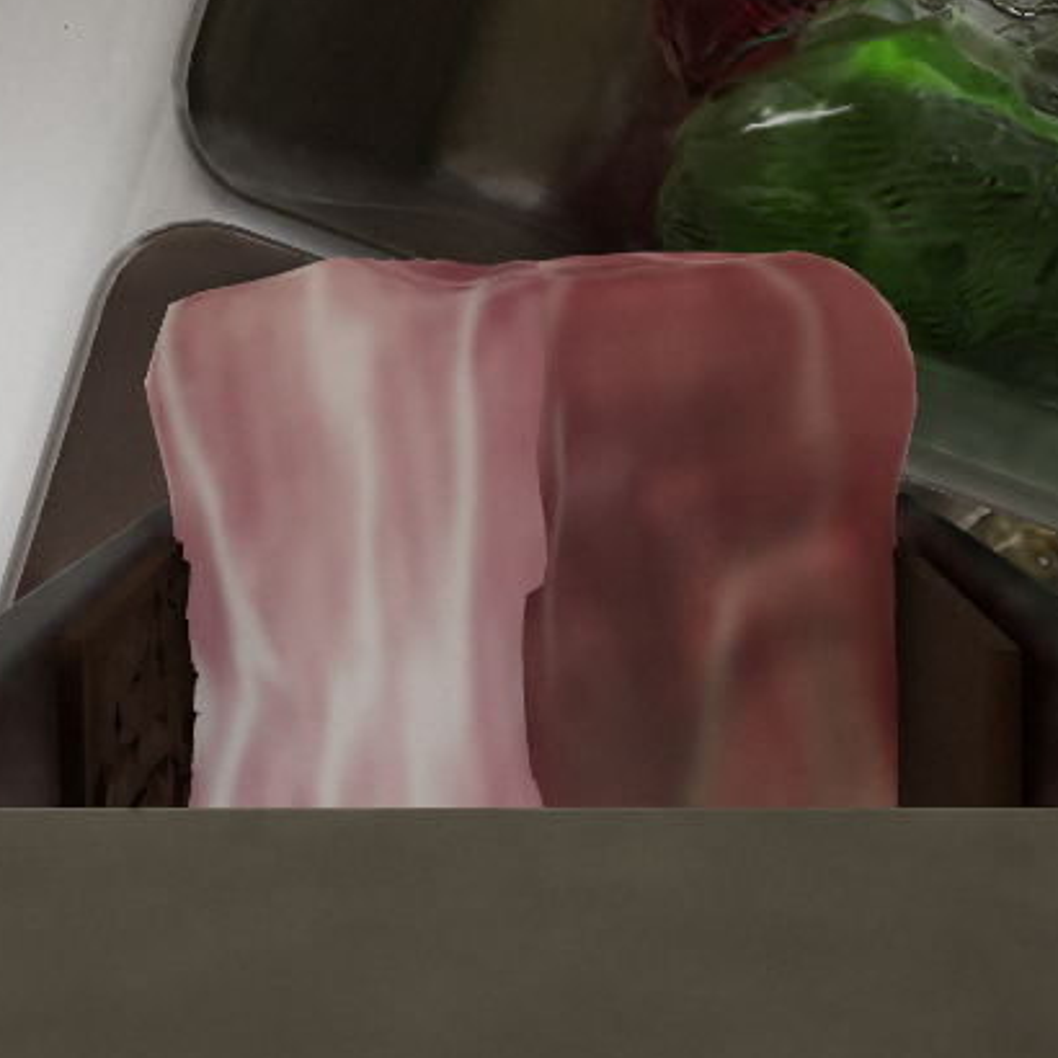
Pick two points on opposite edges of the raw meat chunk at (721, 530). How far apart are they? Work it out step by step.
Real span ≈ 3.3 cm
Edges: (545, 523), (894, 538)
Span in the image = √((894 - 545)² + (538 - 523)²) = 349 px
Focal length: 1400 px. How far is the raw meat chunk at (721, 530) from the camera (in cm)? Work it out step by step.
Depth = focal length · real span / span in the image = 1400 · 3.3 / 349 = 13.2 cm
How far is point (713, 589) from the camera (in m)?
0.129
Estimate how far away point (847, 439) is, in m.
0.127
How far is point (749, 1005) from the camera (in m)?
0.039
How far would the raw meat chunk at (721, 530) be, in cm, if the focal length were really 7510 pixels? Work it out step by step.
Depth = focal length · real span / span in the image = 7510 · 3.3 / 349 = 71.0 cm
